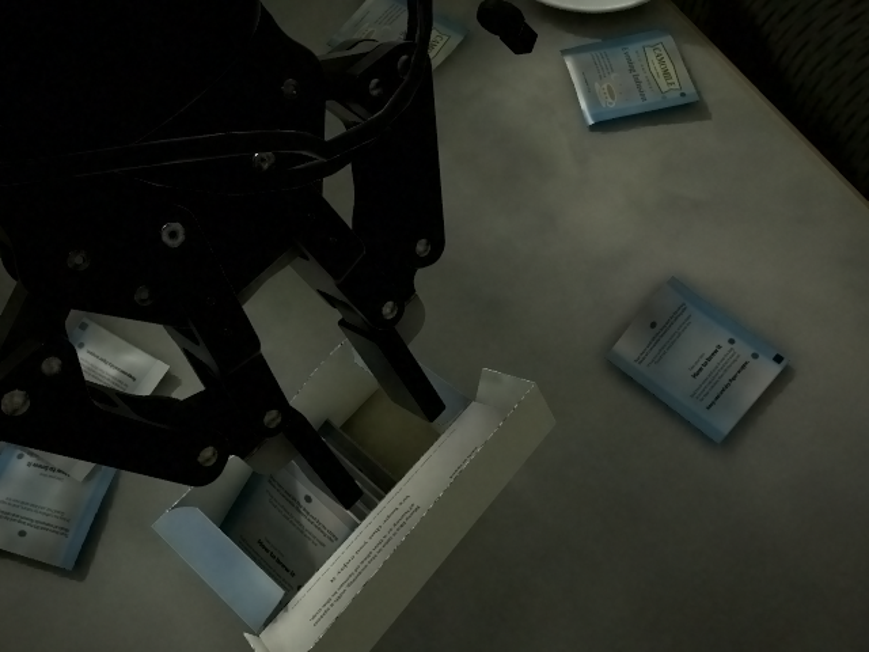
How wide is the packet located at (659, 342), so I know how far to open the claw (m)?

0.076 m

Tell me the distance between the camera and the packet located at (659, 342). Use m.

0.478 m

How far off is the tea sachet located at (629, 87) from whoever took this picture (m)?

0.563 m

Tell me if the tea sachet located at (629, 87) would slide into a 0.12 m opening without touching the sides.

yep

